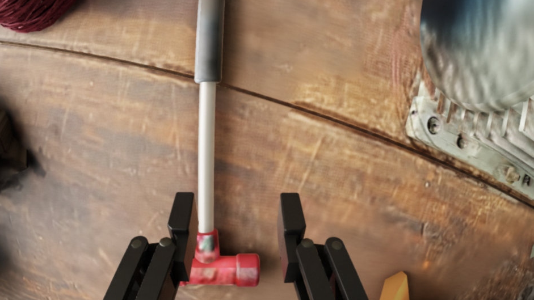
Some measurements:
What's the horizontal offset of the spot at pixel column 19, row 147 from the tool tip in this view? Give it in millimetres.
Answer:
Left 232 millimetres
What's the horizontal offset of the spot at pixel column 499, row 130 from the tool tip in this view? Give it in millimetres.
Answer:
Right 180 millimetres
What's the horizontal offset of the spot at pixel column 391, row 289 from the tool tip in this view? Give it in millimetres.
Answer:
Right 155 millimetres
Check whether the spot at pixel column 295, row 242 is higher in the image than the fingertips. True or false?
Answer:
False
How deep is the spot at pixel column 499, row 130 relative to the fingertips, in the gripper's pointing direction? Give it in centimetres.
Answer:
5.2 centimetres
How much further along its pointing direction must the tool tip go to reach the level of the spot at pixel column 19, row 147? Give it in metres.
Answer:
0.125 metres
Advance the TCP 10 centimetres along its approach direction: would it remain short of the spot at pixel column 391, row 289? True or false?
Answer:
False
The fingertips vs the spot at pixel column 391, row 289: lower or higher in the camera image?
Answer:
Higher
